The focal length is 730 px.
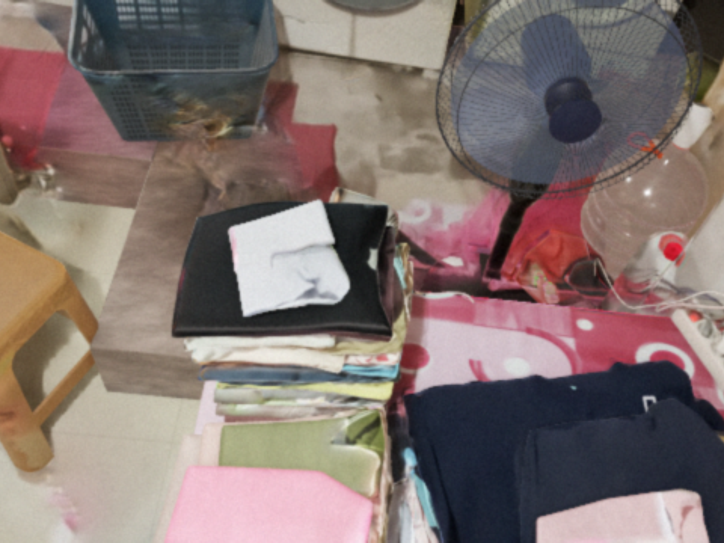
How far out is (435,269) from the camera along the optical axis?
201.9 cm

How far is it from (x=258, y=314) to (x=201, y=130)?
126.2 cm

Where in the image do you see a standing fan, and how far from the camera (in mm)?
(564, 88), 1218 mm

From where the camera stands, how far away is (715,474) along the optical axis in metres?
1.256

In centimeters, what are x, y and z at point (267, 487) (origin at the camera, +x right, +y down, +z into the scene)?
(-12.8, 29.4, 100.4)

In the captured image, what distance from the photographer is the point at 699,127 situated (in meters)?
1.605

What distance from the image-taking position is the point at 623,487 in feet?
4.016

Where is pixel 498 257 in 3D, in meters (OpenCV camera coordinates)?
(0.336, -0.035, 1.794)

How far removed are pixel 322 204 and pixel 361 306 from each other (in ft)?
0.583

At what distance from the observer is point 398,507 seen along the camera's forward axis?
3.951ft

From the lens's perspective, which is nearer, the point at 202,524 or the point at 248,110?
the point at 202,524

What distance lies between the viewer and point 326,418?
1.090 meters

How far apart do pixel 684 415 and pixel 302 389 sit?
69.9cm

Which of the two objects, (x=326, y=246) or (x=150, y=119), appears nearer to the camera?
(x=326, y=246)

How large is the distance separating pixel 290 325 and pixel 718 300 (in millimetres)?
939

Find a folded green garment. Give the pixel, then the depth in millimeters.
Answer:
[273, 445], 1044 millimeters

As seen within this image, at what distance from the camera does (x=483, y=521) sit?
1.189 meters

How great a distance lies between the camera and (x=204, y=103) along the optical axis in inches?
82.41
